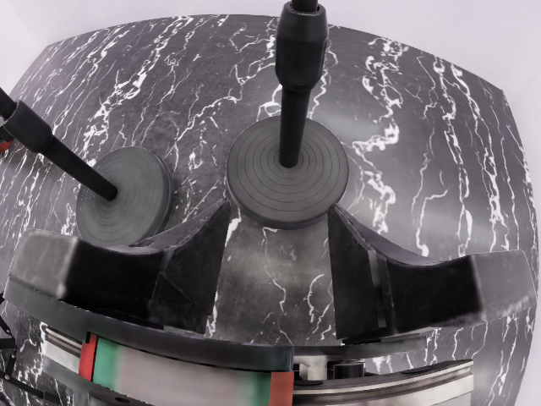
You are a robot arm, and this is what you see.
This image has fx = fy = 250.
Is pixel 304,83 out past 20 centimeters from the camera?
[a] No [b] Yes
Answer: [a] No
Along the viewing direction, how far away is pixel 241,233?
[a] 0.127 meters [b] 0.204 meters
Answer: [b] 0.204 meters
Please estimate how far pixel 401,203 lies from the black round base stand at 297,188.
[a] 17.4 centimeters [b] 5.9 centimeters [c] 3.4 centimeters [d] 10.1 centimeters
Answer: [d] 10.1 centimeters
